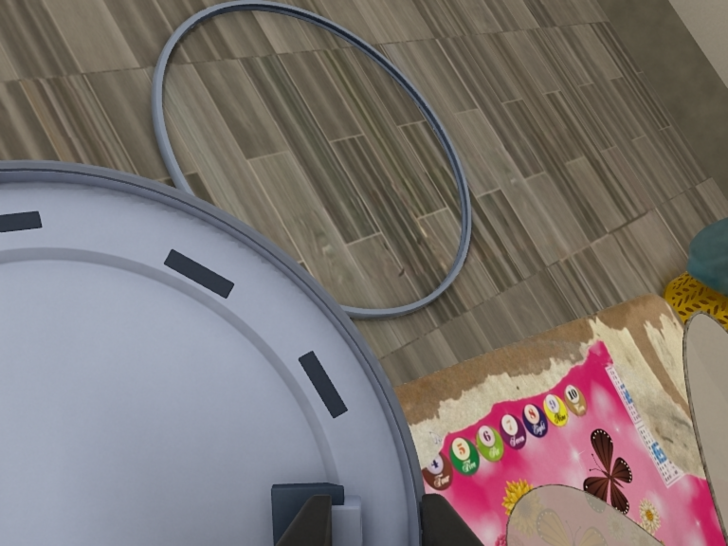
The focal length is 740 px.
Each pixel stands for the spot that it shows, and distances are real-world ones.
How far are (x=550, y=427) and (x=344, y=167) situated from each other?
515 millimetres

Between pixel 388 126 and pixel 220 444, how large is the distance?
0.926 metres

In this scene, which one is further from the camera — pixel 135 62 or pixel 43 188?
pixel 135 62

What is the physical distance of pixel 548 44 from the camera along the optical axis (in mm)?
1397

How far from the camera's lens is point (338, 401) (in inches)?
4.34

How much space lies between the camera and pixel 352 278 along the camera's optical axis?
0.849 metres

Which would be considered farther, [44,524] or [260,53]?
[260,53]

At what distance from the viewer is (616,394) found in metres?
0.544

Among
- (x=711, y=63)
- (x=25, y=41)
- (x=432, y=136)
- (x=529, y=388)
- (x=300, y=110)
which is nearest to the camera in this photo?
(x=529, y=388)

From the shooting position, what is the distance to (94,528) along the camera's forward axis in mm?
115

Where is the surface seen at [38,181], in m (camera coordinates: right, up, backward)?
(-0.047, 0.013, -0.107)

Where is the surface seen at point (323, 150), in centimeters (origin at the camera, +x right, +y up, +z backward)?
(-5.0, 15.1, -91.6)

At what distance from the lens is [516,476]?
1.478 feet

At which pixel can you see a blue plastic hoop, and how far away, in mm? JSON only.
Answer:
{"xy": [394, 70], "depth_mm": 1064}

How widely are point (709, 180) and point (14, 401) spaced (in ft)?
5.380

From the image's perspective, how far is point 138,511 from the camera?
0.375 feet

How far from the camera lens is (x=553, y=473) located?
1.542 feet

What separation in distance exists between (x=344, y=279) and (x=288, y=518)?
0.730m
